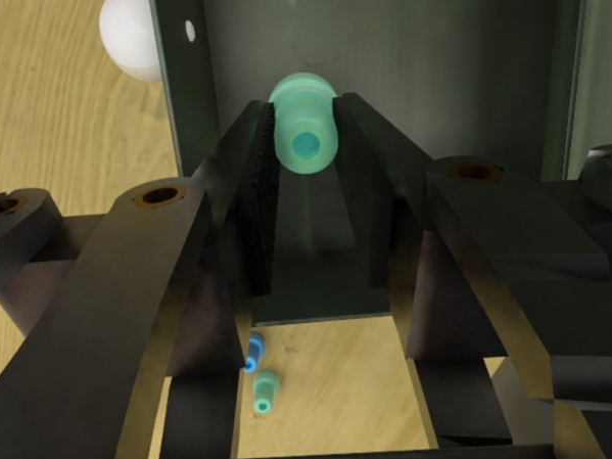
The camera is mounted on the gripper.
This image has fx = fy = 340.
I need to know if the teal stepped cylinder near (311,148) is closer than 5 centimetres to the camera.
nope
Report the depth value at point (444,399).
4.5 centimetres
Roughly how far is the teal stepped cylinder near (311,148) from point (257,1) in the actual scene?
7.7 centimetres
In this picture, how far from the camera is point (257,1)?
13.7 centimetres
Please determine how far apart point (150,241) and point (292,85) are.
8.9 centimetres
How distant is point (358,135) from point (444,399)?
4.9 centimetres
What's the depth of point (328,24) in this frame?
13.9 centimetres
